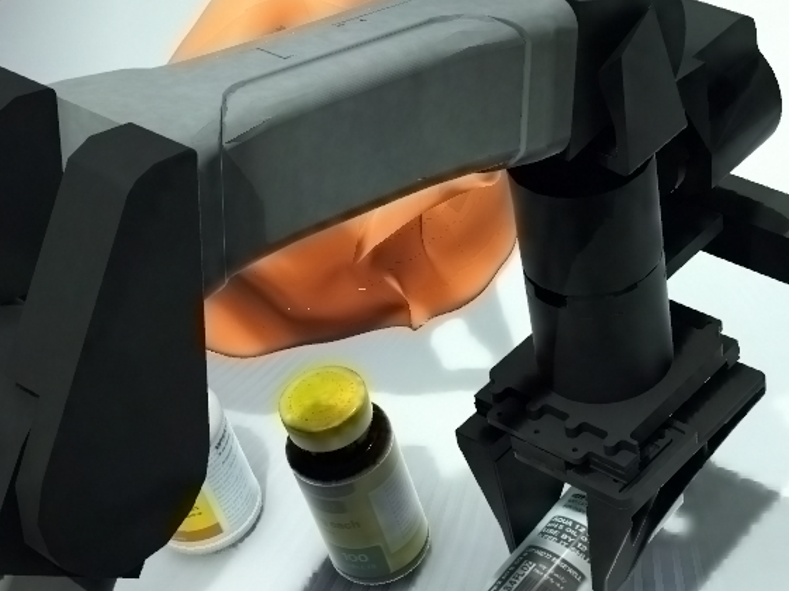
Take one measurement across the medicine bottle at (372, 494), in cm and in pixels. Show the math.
Real size ≈ 4.9 cm
Edge pixels: (313, 519), (411, 479)
Size in pixels = √((411 - 313)² + (519 - 479)²) = 106 px
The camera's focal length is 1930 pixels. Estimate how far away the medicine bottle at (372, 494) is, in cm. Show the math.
Depth = focal length × real size / size in pixels = 1930 × 4.9 / 106 = 89.2 cm
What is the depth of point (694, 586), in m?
0.880
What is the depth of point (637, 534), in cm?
82.0
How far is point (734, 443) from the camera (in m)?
0.930
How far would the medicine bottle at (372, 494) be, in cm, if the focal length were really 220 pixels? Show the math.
Depth = focal length × real size / size in pixels = 220 × 4.9 / 106 = 10.2 cm
